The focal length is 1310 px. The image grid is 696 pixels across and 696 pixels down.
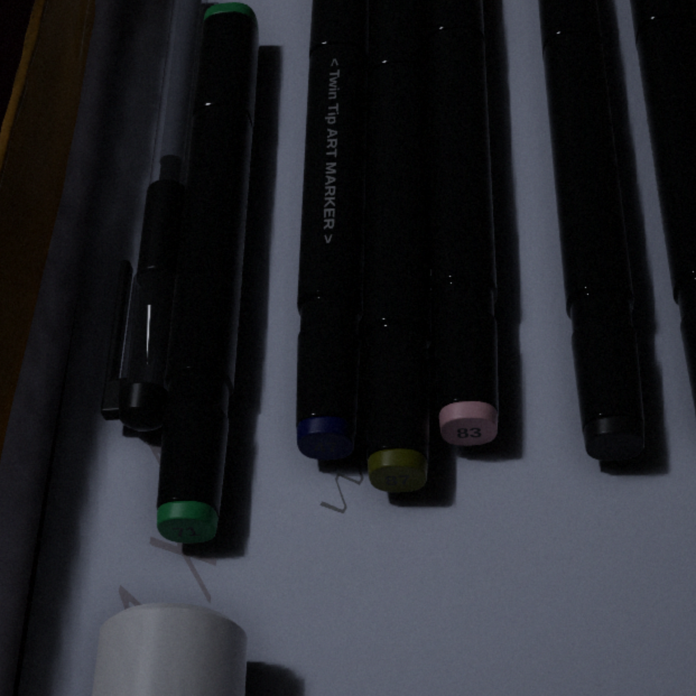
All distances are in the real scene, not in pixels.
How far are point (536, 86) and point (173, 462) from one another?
139mm

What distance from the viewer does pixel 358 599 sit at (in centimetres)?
26.1

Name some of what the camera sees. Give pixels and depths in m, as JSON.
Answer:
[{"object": "black thick marker", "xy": [586, 146], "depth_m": 0.298}]

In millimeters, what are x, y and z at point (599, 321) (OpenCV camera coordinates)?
(52, -6, 272)

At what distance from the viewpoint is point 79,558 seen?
10.81 inches

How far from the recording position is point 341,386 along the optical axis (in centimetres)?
27.3

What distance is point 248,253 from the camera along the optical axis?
0.31 meters

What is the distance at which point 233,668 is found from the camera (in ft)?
0.77

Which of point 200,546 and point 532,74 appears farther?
point 532,74

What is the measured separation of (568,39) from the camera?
1.042 feet

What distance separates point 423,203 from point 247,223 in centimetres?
4.7

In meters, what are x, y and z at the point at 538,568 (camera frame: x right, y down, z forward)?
(0.038, 0.044, 0.260)

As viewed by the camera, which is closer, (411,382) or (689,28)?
(411,382)

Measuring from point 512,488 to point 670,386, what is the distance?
0.136ft

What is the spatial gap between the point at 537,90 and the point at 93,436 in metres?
0.14

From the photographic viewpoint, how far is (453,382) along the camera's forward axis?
0.27 metres

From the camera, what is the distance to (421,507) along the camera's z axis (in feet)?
0.89
